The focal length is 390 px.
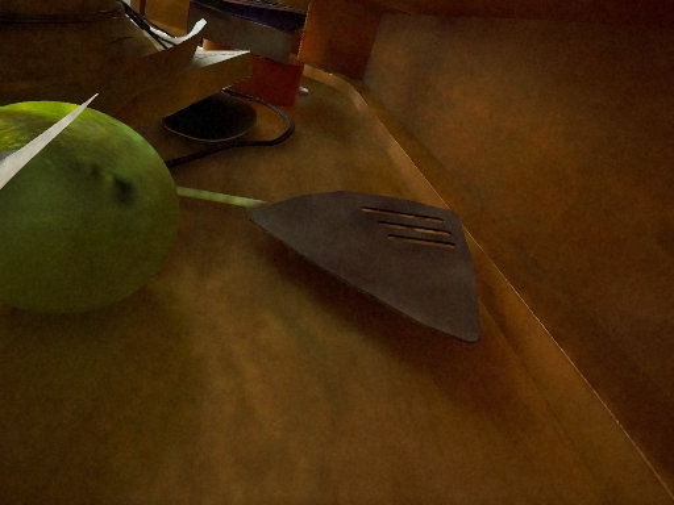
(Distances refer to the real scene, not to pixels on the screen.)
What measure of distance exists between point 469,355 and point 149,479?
12.7 centimetres

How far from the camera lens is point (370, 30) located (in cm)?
76.1

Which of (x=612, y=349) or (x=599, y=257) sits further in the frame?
(x=599, y=257)

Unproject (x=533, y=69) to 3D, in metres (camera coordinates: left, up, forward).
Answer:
(-0.134, 0.125, 0.269)

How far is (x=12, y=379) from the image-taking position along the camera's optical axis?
0.104m

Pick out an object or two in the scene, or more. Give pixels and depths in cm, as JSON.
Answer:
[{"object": "slotted spatula", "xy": [323, 229], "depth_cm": 19.1}]

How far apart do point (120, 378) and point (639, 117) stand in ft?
0.781

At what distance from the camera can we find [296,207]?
0.673ft

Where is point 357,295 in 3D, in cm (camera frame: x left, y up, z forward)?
(-0.9, -2.0, 18.4)

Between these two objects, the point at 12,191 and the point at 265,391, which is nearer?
the point at 12,191

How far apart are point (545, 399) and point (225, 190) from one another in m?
0.195

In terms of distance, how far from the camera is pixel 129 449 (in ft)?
0.322

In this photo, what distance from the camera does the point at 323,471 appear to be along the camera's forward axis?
10.8 centimetres

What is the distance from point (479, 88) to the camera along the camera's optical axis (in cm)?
33.5

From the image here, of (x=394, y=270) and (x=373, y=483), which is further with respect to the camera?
(x=394, y=270)

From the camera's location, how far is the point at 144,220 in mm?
109

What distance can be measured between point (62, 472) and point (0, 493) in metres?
0.011

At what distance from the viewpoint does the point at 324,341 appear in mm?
151
